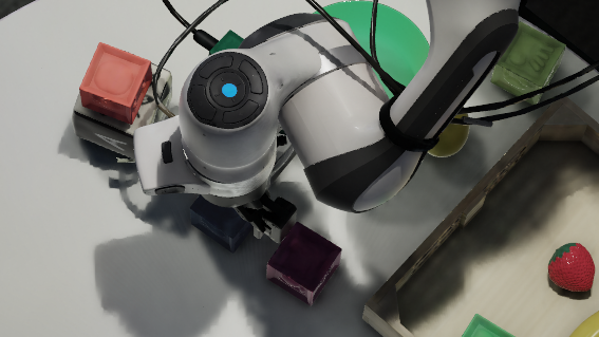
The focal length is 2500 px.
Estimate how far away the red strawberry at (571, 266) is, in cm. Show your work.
Real size ≈ 4.7 cm
Endpoints: (571, 242), (571, 290)
Apparent size = 290 - 242 = 48 px
Distance = focal length * real size / apparent size = 2500 * 4.7 / 48 = 244.8 cm
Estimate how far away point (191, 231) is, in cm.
252.3
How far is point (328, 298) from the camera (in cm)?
250.6
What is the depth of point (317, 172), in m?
2.20
